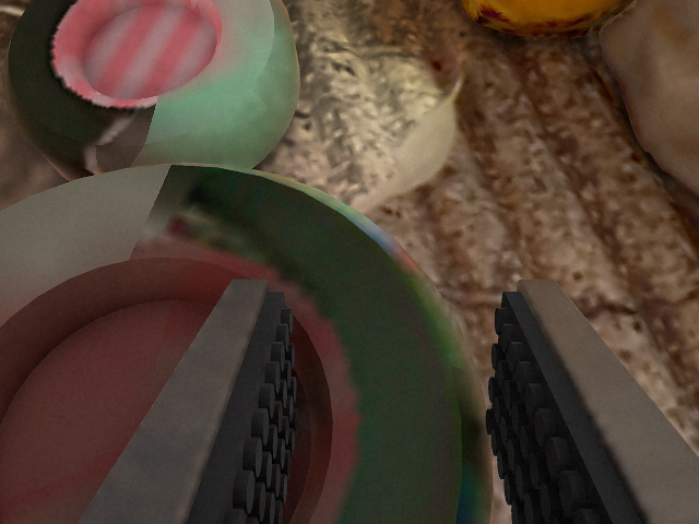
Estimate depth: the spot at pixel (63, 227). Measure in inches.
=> 3.5
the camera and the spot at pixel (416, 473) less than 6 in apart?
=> Yes
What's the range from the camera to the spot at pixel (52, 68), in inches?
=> 7.3
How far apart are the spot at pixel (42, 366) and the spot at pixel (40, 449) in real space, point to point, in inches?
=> 0.5
